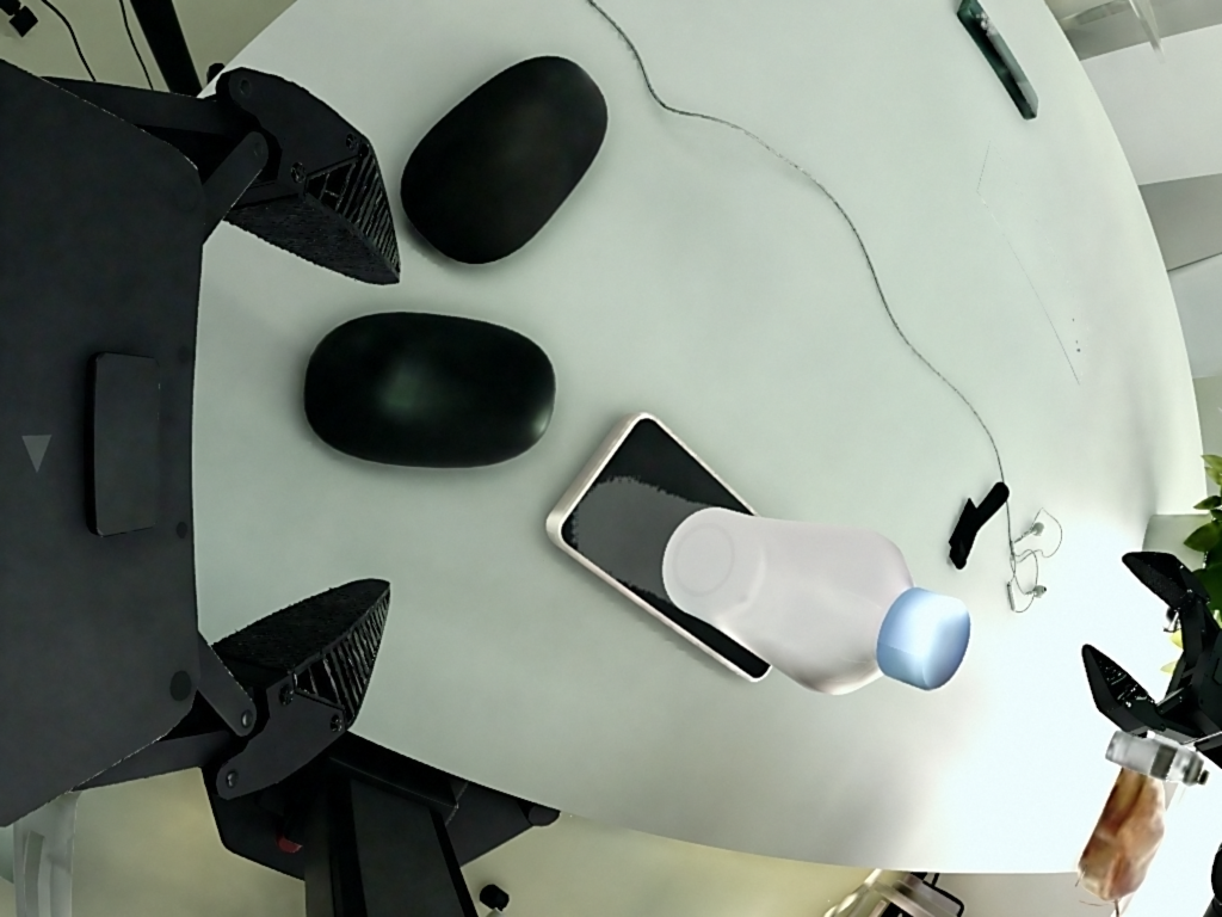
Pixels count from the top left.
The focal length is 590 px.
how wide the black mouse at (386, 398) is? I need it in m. ~0.063 metres
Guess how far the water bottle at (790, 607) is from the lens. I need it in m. ~0.193 metres
